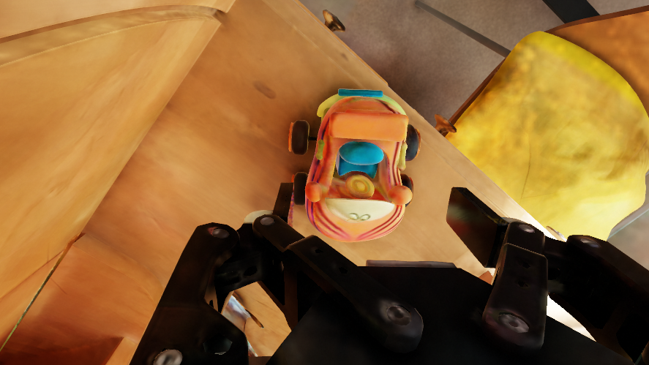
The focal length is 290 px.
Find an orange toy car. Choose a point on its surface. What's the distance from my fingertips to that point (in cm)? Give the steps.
Where the fingertips would meet: at (367, 191), depth ≈ 16.9 cm
Orange toy car: at (353, 182), depth ≈ 20.8 cm
Forward = object depth - fingertip depth = 20.8 - 16.9 = 3.9 cm
Right of the fingertips ≈ -0.2 cm
Down from the fingertips ≈ -0.1 cm
Distance = √(forward² + right² + down²) = √(3.9² + (-0.2)² + (-0.1)²) = 3.9 cm
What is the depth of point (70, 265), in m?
0.27
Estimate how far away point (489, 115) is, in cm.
50.2
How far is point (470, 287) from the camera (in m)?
0.08
